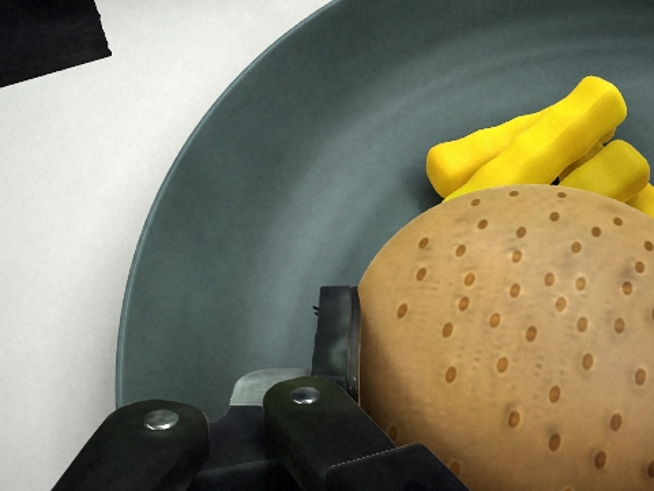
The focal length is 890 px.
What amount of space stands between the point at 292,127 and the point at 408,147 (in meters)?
0.034

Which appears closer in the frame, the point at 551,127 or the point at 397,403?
the point at 397,403

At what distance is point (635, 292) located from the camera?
142 millimetres

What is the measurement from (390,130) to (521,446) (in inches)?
5.38

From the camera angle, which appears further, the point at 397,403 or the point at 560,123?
the point at 560,123

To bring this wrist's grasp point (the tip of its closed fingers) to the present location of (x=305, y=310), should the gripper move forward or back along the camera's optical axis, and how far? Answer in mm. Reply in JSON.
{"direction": "forward", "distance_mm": 55}

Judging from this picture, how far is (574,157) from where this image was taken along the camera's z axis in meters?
0.225

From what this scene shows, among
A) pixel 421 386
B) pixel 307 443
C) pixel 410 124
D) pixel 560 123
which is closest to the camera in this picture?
pixel 307 443

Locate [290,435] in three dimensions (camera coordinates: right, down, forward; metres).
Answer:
(-0.004, 0.023, 0.110)

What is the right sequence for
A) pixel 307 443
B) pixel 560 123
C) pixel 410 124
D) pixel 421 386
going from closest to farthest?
pixel 307 443 < pixel 421 386 < pixel 560 123 < pixel 410 124

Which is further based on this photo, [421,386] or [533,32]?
[533,32]

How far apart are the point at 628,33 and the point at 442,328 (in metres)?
0.160

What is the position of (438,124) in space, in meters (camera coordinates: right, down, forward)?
(0.032, -0.034, 0.255)

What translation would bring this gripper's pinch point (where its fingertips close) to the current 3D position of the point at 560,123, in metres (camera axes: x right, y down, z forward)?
(0.020, -0.045, 0.053)

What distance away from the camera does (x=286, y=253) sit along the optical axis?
0.758ft

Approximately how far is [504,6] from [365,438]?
0.608ft

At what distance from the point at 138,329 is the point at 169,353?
0.012 m

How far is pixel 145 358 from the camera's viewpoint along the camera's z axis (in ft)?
0.626

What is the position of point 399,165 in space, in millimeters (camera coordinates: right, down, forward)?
(20, -22, 248)

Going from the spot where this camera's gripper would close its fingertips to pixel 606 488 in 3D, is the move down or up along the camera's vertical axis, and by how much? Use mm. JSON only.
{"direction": "down", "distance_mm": 21}

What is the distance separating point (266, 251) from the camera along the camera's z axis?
229 mm

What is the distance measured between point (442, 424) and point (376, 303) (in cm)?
2.4

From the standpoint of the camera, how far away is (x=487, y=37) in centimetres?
26.3

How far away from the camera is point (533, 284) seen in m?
0.143

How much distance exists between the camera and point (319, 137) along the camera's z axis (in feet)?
0.807

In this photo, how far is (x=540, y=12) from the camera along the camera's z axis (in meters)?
0.264

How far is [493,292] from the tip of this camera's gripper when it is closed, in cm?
2.9
